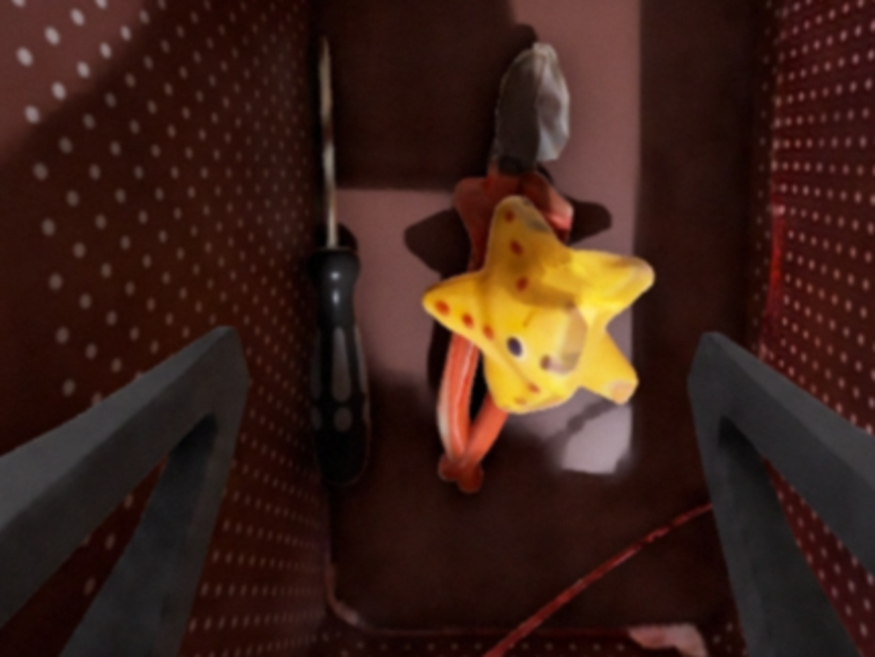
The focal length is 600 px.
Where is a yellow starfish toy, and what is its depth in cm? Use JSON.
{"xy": [545, 311], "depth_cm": 17.2}
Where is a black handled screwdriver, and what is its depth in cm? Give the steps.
Location: (333, 429)
Opposite edges: (329, 65), (341, 485)
Size in the image = sqrt((341 - 329)^2 + (485 - 65)^2) = 420 px
True size: about 14.6 cm
Depth = focal length * true size / size in the image = 600 * 14.6 / 420 = 20.9 cm
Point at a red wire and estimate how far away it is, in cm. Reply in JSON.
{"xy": [553, 604], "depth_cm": 18.7}
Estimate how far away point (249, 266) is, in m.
0.170
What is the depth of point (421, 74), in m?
0.216
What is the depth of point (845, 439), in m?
0.075
